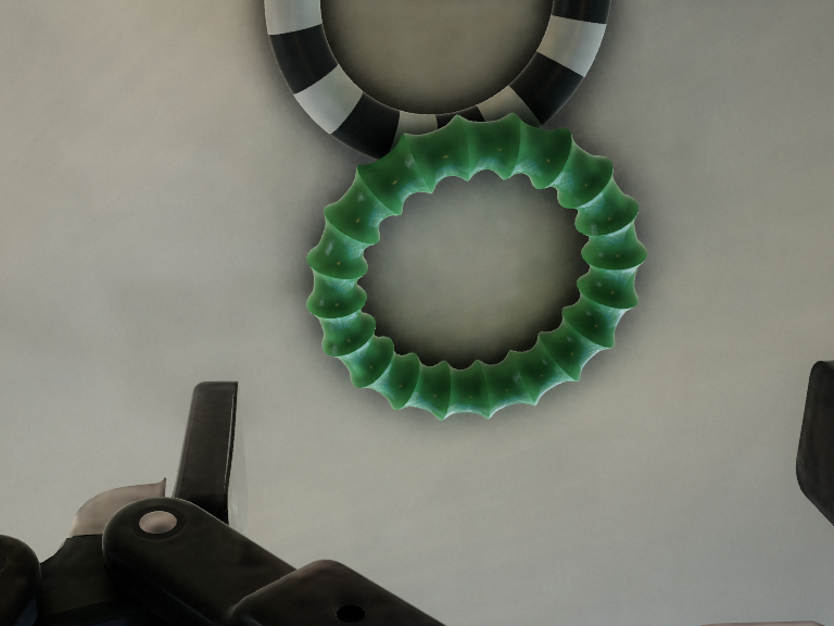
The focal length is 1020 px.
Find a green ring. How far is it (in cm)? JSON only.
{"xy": [621, 250], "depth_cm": 18.9}
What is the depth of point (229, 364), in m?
0.212
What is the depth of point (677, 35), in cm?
18.9
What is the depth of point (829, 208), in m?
0.201
